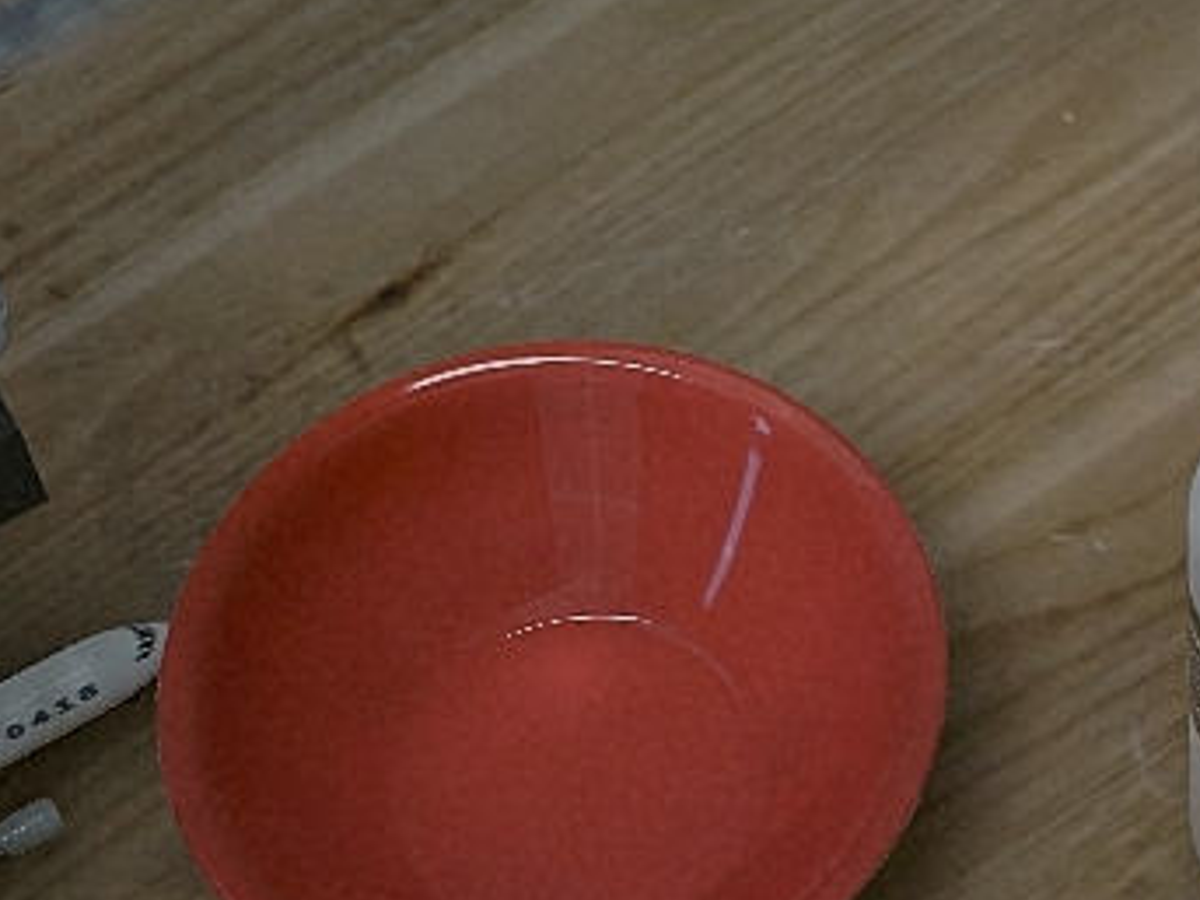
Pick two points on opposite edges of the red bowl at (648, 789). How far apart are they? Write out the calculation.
Real size ≈ 16.5 cm
Edges: (158, 689), (948, 689)
Size in the image = 948 - 158 = 790 px
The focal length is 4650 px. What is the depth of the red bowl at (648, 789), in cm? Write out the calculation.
Depth = focal length × real size / size in the image = 4650 × 16.5 / 790 = 97.1 cm
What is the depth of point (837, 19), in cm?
112.1
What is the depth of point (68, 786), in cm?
102.5
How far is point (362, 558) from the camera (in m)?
1.012
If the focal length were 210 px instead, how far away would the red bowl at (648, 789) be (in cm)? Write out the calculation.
Depth = focal length × real size / size in the image = 210 × 16.5 / 790 = 4.4 cm
